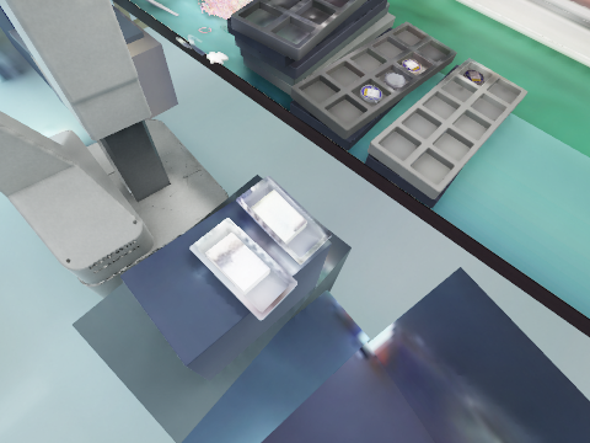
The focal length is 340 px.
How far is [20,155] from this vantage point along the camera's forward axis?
2.647 feet

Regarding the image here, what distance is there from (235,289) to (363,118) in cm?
38.5

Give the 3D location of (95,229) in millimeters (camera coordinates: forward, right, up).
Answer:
(929, -524, -22)

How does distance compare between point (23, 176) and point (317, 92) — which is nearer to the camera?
point (317, 92)

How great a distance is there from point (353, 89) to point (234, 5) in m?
0.384

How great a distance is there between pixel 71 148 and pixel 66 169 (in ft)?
0.375

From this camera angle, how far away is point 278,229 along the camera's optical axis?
2.111 feet

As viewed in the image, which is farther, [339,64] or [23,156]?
[23,156]

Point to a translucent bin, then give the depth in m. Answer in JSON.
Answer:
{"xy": [278, 288], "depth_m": 0.607}

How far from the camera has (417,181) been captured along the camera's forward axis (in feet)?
1.895

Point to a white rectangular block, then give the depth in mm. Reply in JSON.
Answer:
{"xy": [245, 262], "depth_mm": 605}

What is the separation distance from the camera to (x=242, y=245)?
62.1 centimetres

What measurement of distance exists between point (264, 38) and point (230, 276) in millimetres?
429

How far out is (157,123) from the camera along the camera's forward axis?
131.8 centimetres

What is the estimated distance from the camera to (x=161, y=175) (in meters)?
1.128

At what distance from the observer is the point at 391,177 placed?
2.020ft

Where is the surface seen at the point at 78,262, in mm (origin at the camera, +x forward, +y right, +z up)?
(910, -557, -107)

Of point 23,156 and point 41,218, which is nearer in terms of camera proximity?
point 23,156

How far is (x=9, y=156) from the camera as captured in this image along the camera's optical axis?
793 mm
